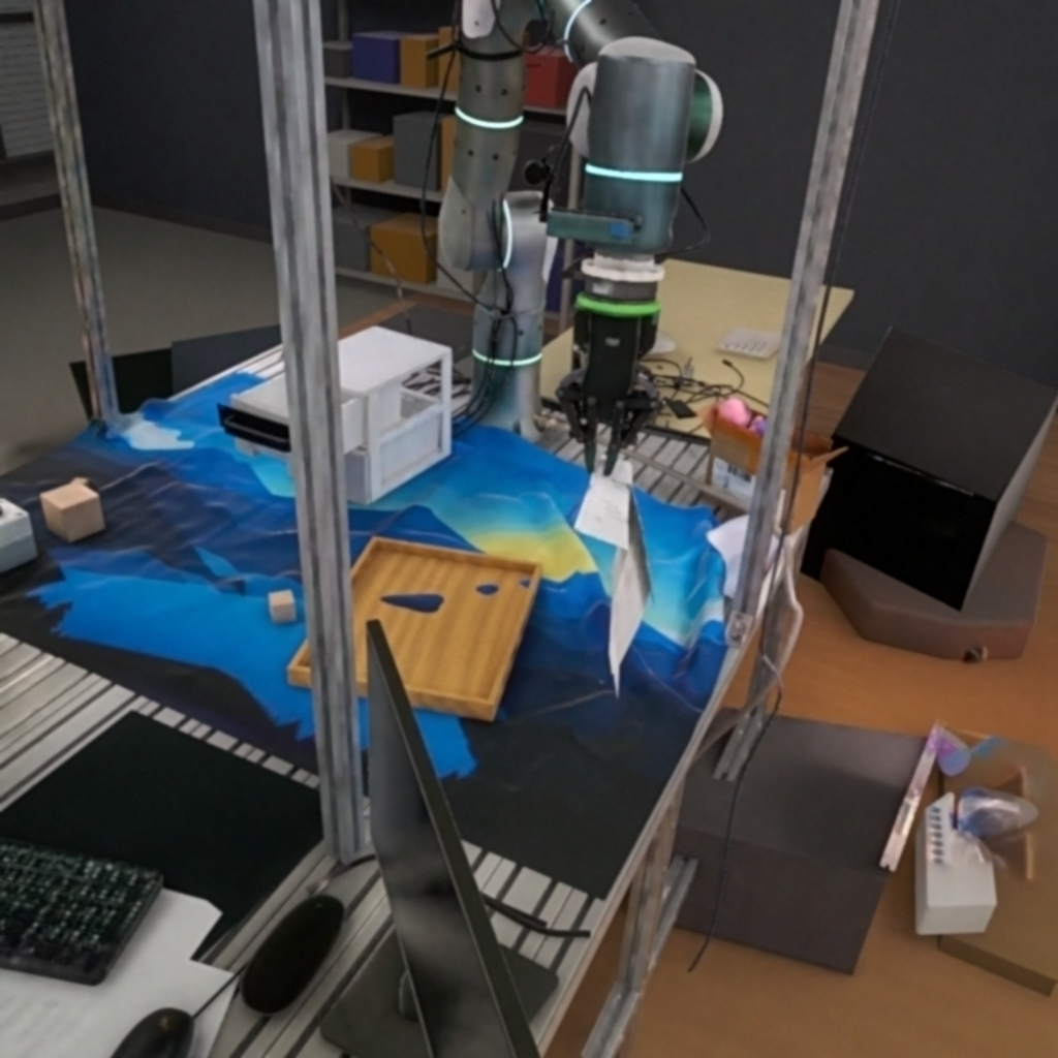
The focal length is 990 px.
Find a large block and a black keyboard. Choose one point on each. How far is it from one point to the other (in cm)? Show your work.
Large block: at (78, 503), depth ≈ 146.3 cm
Black keyboard: at (83, 896), depth ≈ 93.5 cm
Offset in the image plane ≈ 45.4 cm
Depth offset = 146.3 - 93.5 = 52.8 cm
Straight-line distance = sqrt(offset in the image plane^2 + depth offset^2) = sqrt(45.4^2 + 52.8^2) = 69.6 cm
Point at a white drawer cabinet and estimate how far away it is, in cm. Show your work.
Pixel: (371, 349)
Edges: (393, 331), (402, 483)
Size in pixels = sqrt((402 - 393)^2 + (483 - 331)^2) = 152 px
Real size ≈ 26.9 cm
Depth = focal length * real size / size in pixels = 990 * 26.9 / 152 = 175.2 cm
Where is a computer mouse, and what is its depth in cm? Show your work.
Pixel: (322, 925)
Edges: (251, 1010), (335, 897)
Size in pixels = sqrt((335 - 251)^2 + (1010 - 897)^2) = 141 px
Real size ≈ 12.3 cm
Depth = focal length * real size / size in pixels = 990 * 12.3 / 141 = 86.4 cm
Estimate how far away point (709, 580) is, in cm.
140.0
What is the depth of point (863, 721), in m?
2.36
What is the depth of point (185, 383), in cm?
265.8
